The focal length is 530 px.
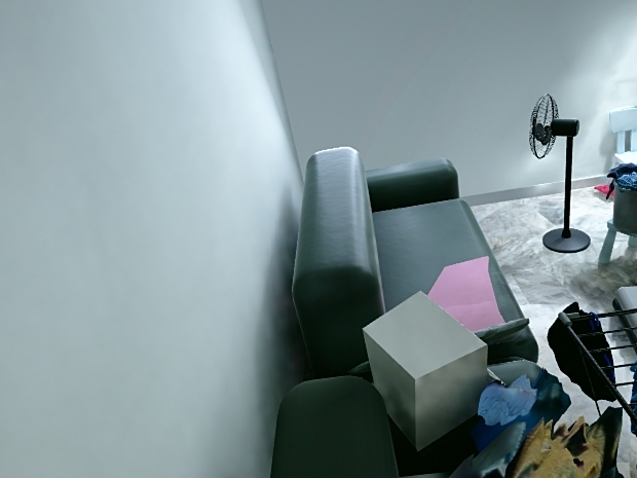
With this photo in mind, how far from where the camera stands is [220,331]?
1.772 meters

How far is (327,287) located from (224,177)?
603 mm

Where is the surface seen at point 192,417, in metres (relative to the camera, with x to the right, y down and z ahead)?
(-0.340, 0.483, 1.442)

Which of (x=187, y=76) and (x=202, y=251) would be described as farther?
(x=187, y=76)

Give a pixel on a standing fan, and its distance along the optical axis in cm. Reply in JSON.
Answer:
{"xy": [555, 236], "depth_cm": 368.7}

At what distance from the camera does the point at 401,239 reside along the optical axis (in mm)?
3261

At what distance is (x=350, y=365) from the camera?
234.4 cm

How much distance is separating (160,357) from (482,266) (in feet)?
6.522

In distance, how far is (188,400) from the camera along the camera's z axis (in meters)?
1.433

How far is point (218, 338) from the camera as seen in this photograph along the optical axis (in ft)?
5.712

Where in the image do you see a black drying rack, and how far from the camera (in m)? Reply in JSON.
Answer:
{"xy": [567, 324], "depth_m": 1.817}

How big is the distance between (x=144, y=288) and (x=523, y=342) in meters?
1.722

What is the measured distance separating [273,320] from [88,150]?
156.2cm

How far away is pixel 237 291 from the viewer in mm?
2040

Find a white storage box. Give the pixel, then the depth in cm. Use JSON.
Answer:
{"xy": [412, 354], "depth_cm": 167.5}

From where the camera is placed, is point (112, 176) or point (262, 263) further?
point (262, 263)

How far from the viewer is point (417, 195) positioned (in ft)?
11.903

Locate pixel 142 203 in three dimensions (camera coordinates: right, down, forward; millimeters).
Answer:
(-442, -90, 1341)

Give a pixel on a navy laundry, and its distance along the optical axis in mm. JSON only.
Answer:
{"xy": [615, 174], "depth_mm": 3086}

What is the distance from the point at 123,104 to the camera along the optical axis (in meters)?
1.323

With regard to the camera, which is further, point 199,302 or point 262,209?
point 262,209
